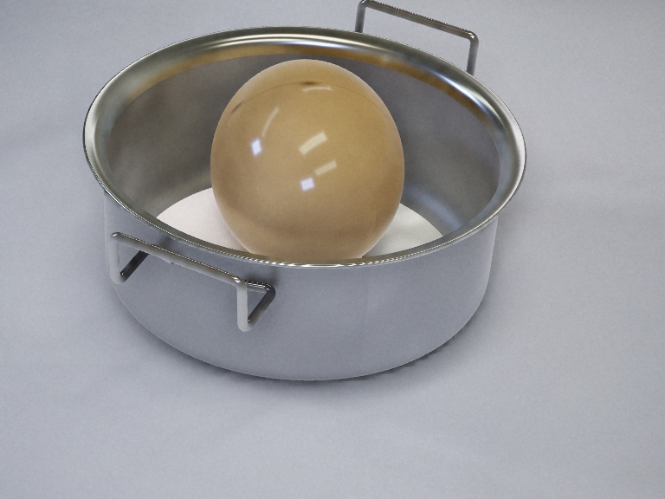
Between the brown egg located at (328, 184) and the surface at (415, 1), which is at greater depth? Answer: the surface at (415, 1)
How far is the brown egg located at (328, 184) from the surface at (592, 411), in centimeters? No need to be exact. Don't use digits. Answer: eight centimetres
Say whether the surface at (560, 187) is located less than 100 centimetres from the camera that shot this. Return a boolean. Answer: true
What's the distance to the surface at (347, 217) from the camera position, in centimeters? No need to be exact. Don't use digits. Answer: fifty centimetres
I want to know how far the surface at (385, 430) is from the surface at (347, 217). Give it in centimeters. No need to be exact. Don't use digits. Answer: five centimetres
